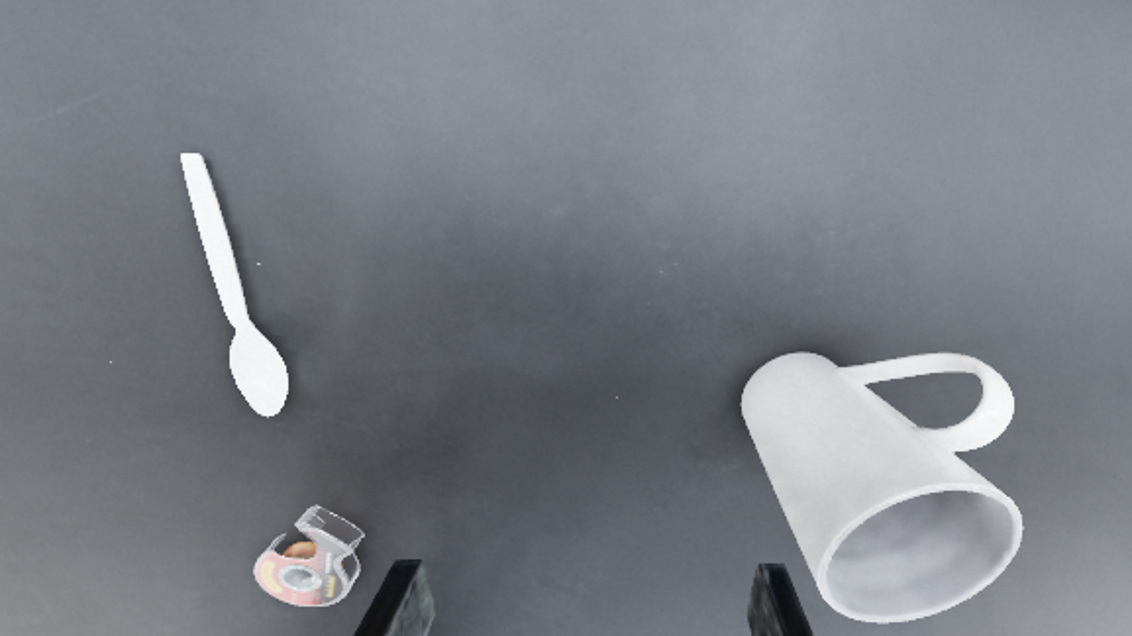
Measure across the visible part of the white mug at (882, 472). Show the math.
Physical size: about 12.5 cm
Edge pixels: (875, 363), (892, 622)
Size in the image = sqrt((892 - 875)^2 + (622 - 363)^2) = 260 px
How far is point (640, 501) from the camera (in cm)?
33.3
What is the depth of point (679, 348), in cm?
27.7
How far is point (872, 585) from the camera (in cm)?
21.4
